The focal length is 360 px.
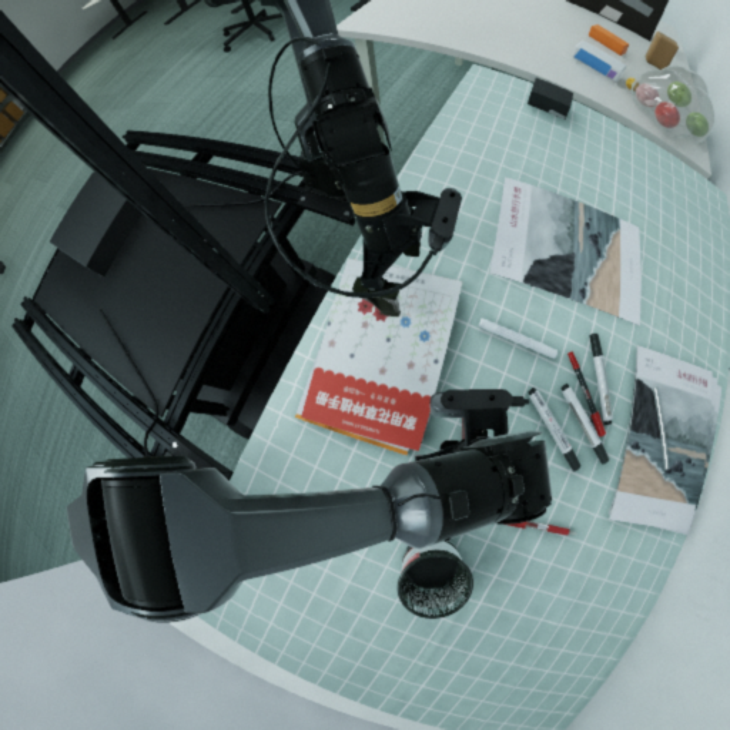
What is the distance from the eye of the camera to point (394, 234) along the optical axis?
367 mm

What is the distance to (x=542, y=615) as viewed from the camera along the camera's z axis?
420 millimetres

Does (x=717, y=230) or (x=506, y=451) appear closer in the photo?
(x=506, y=451)

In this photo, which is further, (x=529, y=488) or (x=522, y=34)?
(x=522, y=34)

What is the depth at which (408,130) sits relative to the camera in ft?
4.84

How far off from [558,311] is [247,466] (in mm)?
542

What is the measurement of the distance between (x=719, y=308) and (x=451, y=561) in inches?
27.99

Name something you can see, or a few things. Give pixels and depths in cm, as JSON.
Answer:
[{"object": "black block", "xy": [543, 93], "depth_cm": 54.1}, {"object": "book", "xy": [402, 451], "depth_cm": 48.1}, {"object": "brochure", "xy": [585, 245], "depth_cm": 51.5}, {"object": "black mesh pen holder", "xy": [432, 575], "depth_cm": 45.3}, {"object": "white marker", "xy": [588, 431], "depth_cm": 45.3}]

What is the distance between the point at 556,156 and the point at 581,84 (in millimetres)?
324

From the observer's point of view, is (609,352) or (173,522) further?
(609,352)

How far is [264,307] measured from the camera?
598 mm

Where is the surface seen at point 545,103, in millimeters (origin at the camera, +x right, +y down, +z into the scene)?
(388, -563, 557)

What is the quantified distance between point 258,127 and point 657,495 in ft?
7.15

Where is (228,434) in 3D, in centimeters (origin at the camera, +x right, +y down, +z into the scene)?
(-52.8, 26.8, 130.4)

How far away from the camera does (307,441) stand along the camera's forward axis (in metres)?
0.51

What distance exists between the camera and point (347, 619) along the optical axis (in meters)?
0.46

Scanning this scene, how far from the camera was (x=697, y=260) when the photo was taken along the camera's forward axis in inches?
19.08

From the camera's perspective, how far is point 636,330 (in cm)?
48.2
